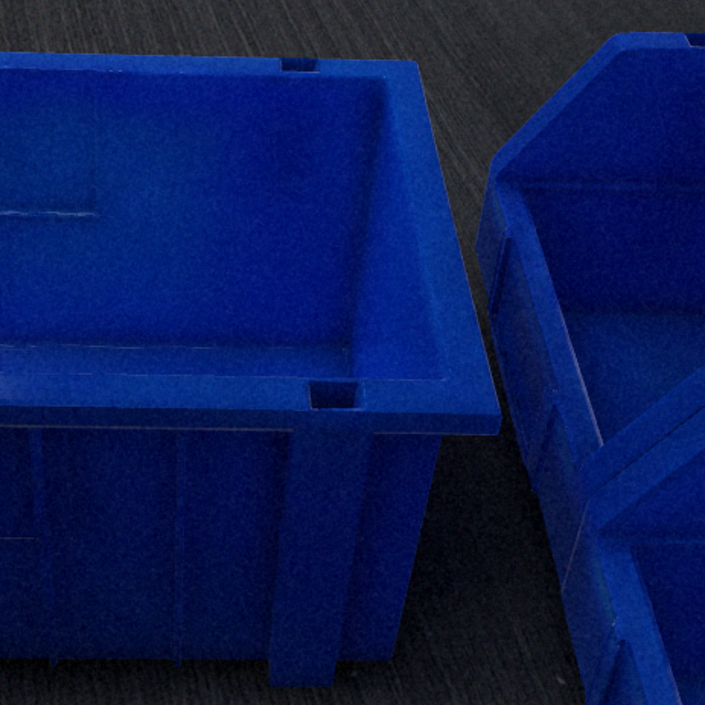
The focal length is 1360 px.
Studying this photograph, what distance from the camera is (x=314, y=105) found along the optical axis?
1.358ft

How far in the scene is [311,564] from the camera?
1.132 feet

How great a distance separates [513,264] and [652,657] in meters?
0.150

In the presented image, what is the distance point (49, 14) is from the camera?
2.093 feet

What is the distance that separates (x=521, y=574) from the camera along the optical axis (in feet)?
1.384

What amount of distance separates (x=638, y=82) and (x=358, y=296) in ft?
0.378

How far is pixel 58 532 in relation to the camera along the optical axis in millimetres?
340

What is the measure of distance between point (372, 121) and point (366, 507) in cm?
13.3

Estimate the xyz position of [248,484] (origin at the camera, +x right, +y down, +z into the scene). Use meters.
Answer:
(-0.025, 0.032, 0.336)

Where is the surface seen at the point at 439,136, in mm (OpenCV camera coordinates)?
(38, -94, 590)

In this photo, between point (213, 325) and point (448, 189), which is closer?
point (213, 325)

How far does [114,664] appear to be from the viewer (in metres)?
0.384

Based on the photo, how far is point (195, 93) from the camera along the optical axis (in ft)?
1.335

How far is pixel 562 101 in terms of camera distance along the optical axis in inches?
17.75

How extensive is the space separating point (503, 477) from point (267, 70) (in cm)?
15.1

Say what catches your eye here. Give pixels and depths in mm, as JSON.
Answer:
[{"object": "blue bin", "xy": [140, 250], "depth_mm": 445}]
